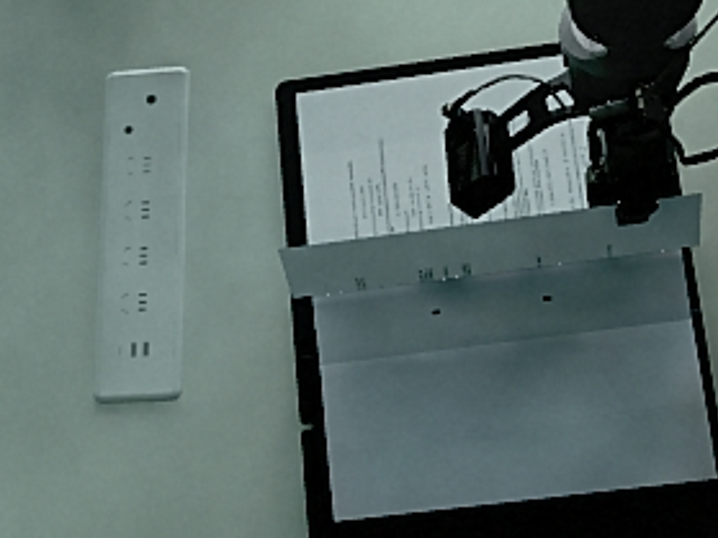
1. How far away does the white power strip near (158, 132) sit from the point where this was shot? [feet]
4.3ft.
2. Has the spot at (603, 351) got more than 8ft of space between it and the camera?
No.
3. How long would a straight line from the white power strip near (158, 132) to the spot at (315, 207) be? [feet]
0.5ft.
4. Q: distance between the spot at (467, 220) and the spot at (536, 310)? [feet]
0.3ft.
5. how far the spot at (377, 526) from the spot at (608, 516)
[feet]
0.6ft.
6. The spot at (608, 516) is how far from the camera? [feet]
3.8ft.
